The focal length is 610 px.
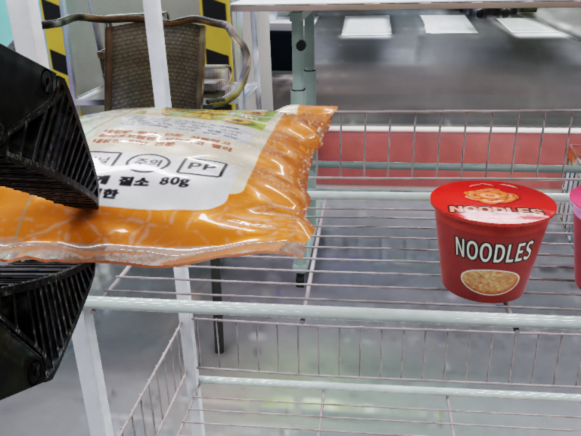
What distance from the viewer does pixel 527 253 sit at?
455 mm

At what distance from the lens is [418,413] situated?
1216 millimetres

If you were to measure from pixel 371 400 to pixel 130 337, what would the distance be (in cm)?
60.4

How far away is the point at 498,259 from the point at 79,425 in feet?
3.338

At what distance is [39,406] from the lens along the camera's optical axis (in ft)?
4.138

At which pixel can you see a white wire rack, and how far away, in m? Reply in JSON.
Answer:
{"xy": [100, 409], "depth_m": 0.522}

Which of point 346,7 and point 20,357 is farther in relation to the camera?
point 346,7

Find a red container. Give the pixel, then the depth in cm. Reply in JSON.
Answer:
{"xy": [486, 235], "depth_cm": 44.3}

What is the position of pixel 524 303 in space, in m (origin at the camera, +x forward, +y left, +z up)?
(1.586, -0.607, -0.223)

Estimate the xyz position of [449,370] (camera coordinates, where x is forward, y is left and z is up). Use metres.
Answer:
(1.339, -0.349, -0.334)

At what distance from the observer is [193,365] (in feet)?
2.620

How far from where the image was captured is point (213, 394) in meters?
1.282

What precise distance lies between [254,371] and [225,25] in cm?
93.8

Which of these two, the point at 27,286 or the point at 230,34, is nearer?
the point at 27,286

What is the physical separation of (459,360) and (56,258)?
4.303ft

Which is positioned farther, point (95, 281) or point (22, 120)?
point (95, 281)

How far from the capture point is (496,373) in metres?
1.326

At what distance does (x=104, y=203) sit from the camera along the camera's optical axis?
0.661 ft

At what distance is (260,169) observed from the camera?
0.754 feet
